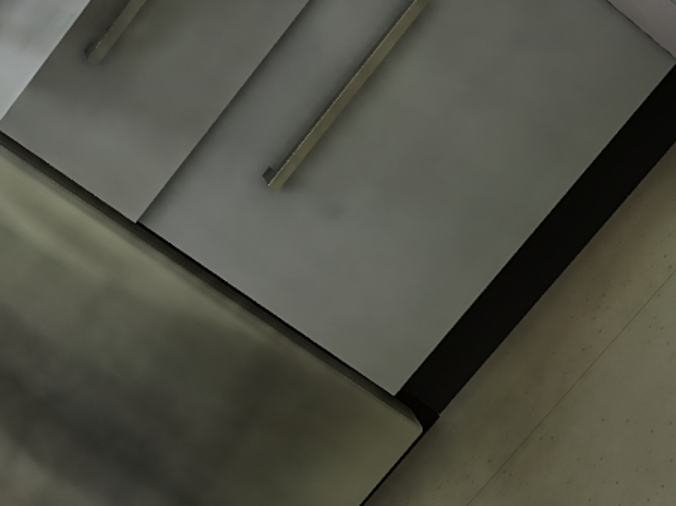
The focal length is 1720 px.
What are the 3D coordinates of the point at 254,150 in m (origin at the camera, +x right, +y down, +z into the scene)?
(-0.083, -0.101, 1.698)

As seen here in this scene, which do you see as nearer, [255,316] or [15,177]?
[15,177]

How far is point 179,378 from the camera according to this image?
1763 millimetres

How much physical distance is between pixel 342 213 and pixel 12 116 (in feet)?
1.14

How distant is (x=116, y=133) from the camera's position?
1650 millimetres

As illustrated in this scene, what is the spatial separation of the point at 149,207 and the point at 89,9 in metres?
0.21

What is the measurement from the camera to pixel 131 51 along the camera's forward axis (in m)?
1.62

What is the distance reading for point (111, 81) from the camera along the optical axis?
1.63 meters

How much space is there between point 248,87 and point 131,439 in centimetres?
39.0

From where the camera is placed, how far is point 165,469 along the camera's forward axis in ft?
5.90

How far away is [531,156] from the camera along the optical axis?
176.6 cm

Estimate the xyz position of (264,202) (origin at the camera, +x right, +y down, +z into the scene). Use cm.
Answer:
(-7.3, -5.0, 172.0)

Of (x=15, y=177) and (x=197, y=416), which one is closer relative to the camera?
(x=15, y=177)

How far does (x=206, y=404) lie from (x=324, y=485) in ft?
0.55

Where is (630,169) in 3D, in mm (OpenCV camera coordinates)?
(312, -89, 1885)

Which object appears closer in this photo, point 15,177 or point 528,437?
point 15,177

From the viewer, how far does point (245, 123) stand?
1.69m

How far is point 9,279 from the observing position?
167.9cm

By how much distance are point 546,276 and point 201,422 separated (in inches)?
16.40

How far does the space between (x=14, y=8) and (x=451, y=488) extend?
779 millimetres

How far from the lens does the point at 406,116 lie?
1.72 m
